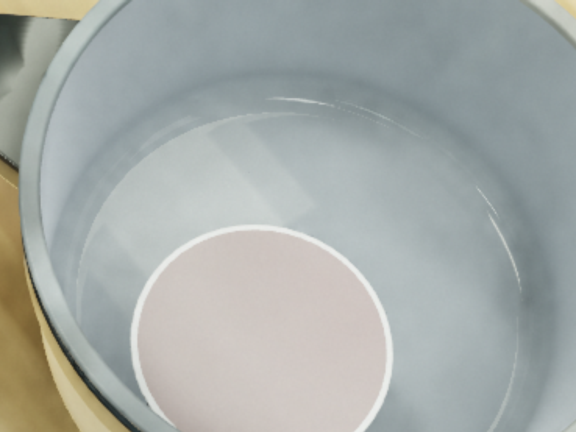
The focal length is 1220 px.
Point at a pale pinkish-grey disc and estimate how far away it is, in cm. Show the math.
Pixel: (258, 336)
Edge pixels: (145, 285), (382, 403)
Size in pixels = √((382 - 145)² + (403 - 285)²) = 265 px
True size ≈ 5.0 cm
Distance = focal length · true size / size in pixels = 1220 · 5.0 / 265 = 23.0 cm
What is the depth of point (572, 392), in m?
0.248
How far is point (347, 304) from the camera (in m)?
0.237
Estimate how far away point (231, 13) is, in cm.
27.2
